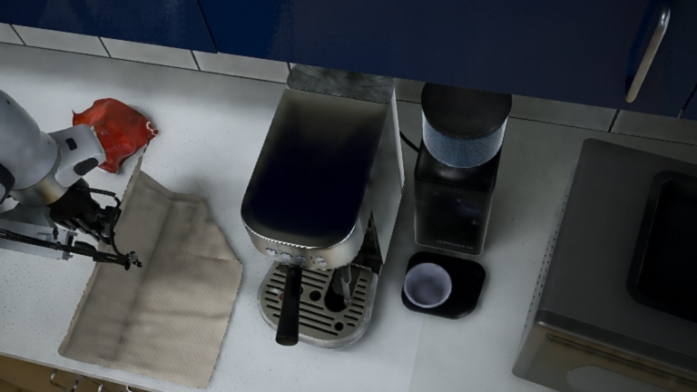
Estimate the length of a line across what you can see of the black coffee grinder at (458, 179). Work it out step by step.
Physical size ≈ 11.6 cm
Edges: (414, 171), (494, 186)
Apparent size = √((494 − 414)² + (186 − 171)²) = 81 px
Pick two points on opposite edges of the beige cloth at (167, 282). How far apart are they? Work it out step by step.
Physical size ≈ 32.4 cm
Edges: (130, 371), (203, 199)
Apparent size = √((203 − 130)² + (371 − 199)²) = 187 px
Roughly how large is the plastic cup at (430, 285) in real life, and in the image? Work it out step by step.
Physical size ≈ 7.6 cm
Edges: (404, 285), (451, 285)
Apparent size = 451 − 404 = 47 px
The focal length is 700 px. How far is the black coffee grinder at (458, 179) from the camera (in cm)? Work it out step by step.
Depth = focal length × physical size ÷ apparent size = 700 × 11.6 ÷ 81 = 100.2 cm
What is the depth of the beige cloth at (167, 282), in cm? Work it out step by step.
Depth = focal length × physical size ÷ apparent size = 700 × 32.4 ÷ 187 = 121.3 cm
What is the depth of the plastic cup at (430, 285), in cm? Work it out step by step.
Depth = focal length × physical size ÷ apparent size = 700 × 7.6 ÷ 47 = 113.2 cm
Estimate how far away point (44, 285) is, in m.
1.244
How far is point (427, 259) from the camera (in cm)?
118.8
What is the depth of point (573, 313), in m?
0.863
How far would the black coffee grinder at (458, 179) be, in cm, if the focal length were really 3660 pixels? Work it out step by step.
Depth = focal length × physical size ÷ apparent size = 3660 × 11.6 ÷ 81 = 524.1 cm
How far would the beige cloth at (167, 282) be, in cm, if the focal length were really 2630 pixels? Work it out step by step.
Depth = focal length × physical size ÷ apparent size = 2630 × 32.4 ÷ 187 = 455.7 cm
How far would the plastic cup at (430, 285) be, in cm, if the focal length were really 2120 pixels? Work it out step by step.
Depth = focal length × physical size ÷ apparent size = 2120 × 7.6 ÷ 47 = 342.8 cm
